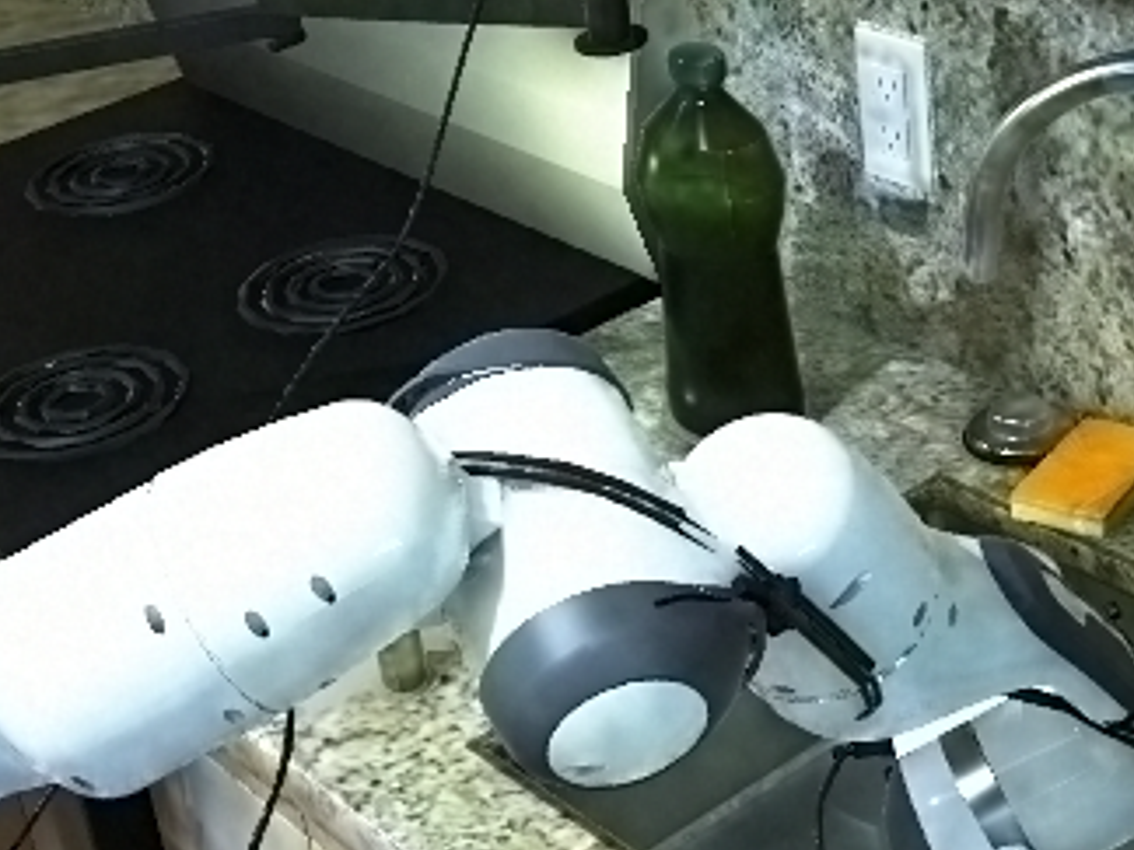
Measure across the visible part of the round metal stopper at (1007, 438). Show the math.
True size ≈ 6.3 cm
Opposite edges: (985, 461), (1046, 400)
Size in the image = √((1046 − 985)² + (461 − 400)²) = 86 px
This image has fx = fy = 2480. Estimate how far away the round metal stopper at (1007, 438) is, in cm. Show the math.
Distance = focal length × true size ÷ size in the image = 2480 × 6.3 ÷ 86 = 181.7 cm
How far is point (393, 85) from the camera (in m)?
2.166
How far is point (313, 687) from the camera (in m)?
0.998
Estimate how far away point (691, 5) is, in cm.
191.9
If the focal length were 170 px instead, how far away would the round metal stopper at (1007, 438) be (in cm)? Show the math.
Distance = focal length × true size ÷ size in the image = 170 × 6.3 ÷ 86 = 12.5 cm
